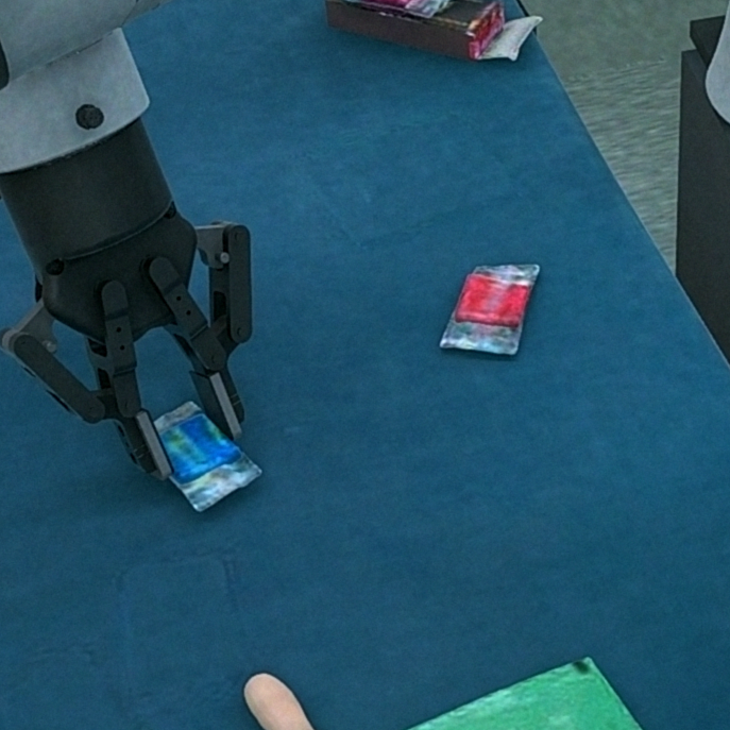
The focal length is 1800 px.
Input: I need to know if the dark open box at 471,19 is closer than 70 centimeters to the camera.
Output: no
Input: I need to know if the red wrapped candy at 488,287 is closer than 70 centimeters to the camera.
Output: no
Input: I need to know if the blue wrapped candy at 198,462 is closer than 70 centimeters to the camera.
Output: no
Input: I need to know if the point at 118,274 is closer than 40 centimeters to the camera.
Output: no
